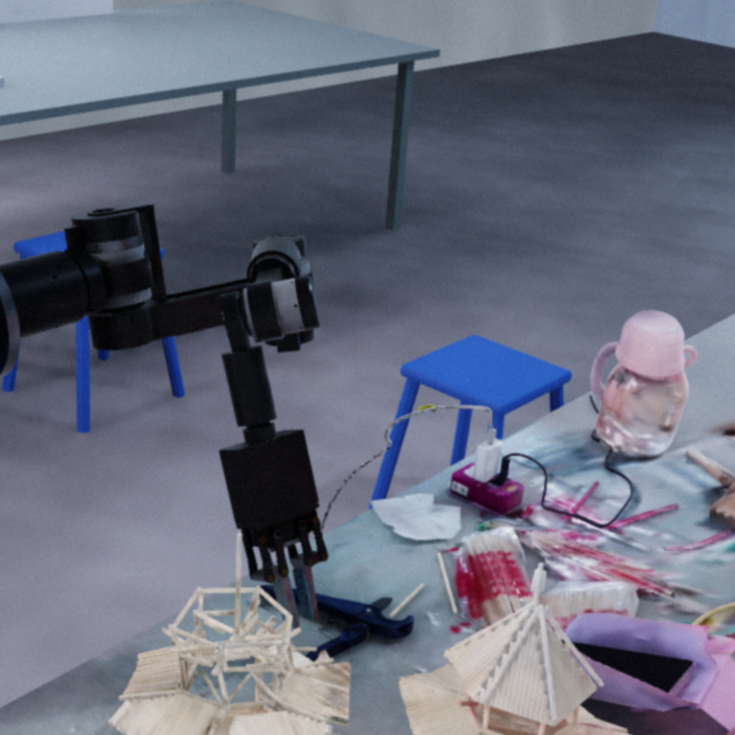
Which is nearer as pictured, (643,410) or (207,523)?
(643,410)

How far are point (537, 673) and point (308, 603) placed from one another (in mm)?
369

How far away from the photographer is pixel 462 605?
5.162 feet

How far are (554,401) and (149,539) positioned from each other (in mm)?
1032

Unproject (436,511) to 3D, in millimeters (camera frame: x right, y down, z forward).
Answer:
(98, 205, 1779)

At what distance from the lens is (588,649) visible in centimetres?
147.9

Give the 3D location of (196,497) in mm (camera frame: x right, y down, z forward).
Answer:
(-438, 333, 3223)

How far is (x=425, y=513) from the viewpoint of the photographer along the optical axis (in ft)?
5.820

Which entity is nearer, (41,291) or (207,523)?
(41,291)

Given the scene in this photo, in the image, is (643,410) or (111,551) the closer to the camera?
(643,410)

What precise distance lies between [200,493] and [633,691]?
6.651ft

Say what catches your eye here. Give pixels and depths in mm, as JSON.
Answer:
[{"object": "white tissue", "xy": [421, 513], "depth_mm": 1774}]

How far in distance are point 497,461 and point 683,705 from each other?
537 mm

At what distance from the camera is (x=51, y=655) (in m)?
2.600

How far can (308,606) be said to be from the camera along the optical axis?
1.454 meters

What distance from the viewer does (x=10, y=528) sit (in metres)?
3.031

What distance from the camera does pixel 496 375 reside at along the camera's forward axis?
294.0cm

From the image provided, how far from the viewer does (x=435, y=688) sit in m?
1.250
